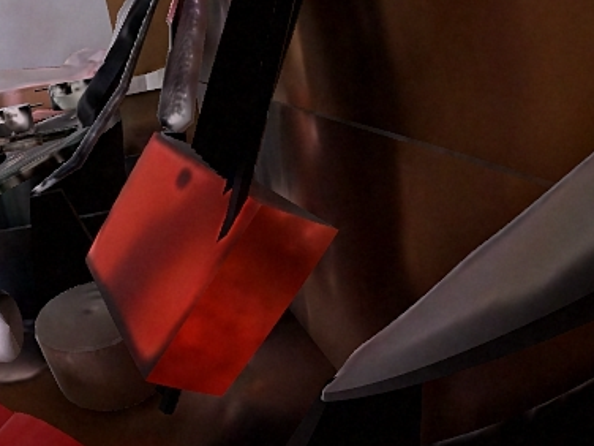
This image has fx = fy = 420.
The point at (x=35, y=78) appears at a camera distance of 0.251 metres.
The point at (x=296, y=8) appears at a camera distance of 0.067 metres.
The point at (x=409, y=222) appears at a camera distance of 0.081 metres.
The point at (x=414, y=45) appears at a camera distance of 0.066 metres.
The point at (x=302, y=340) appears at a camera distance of 0.152 metres.
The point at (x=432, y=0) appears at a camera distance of 0.058 metres.
